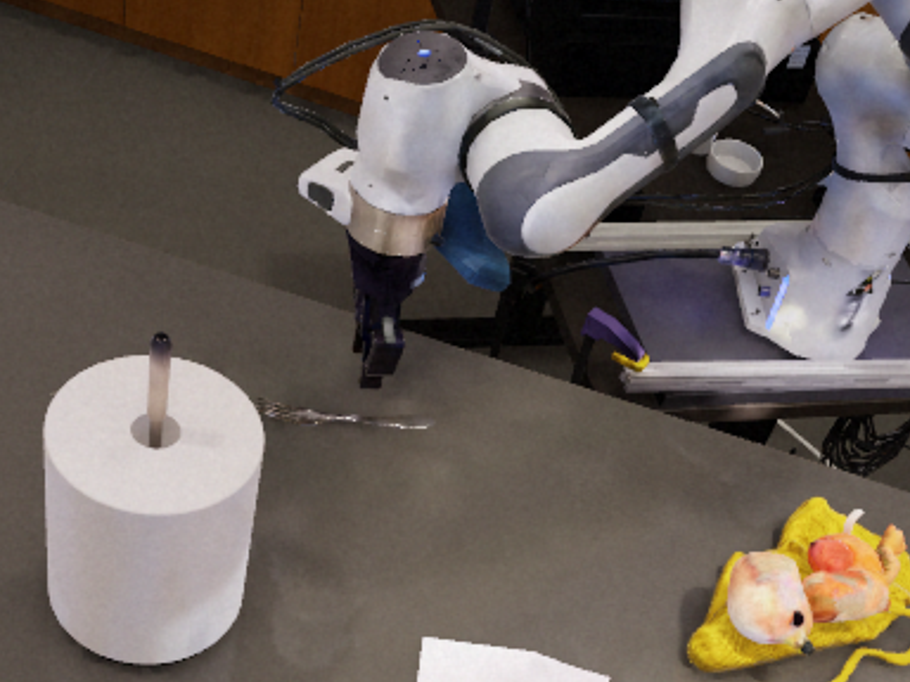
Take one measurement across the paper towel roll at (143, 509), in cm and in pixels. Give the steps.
Real size ≈ 16.2 cm
Edge pixels: (45, 509), (253, 509)
Apparent size = 253 − 45 = 208 px
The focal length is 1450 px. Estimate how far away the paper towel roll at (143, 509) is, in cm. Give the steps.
Depth = focal length × real size ÷ apparent size = 1450 × 16.2 ÷ 208 = 112.9 cm
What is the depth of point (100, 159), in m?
3.07
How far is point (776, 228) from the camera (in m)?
1.81
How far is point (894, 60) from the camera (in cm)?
151.9
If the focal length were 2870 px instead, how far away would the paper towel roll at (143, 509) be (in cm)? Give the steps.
Depth = focal length × real size ÷ apparent size = 2870 × 16.2 ÷ 208 = 223.5 cm
